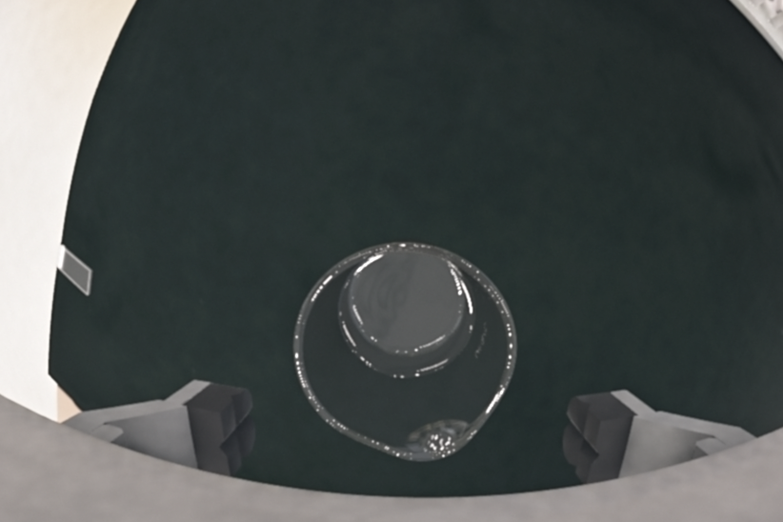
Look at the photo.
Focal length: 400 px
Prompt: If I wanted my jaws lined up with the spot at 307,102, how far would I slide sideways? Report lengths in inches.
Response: left 2 inches

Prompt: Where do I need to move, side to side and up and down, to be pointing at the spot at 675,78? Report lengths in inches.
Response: right 7 inches, up 6 inches

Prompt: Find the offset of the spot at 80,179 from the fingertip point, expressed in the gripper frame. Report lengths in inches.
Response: left 9 inches, up 3 inches, forward 5 inches

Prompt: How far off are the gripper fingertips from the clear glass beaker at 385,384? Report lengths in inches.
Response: 3 inches

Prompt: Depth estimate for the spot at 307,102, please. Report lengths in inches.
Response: 8 inches

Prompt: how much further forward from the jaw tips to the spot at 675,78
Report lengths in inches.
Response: 5 inches

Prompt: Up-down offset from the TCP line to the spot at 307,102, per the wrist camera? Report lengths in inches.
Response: up 5 inches

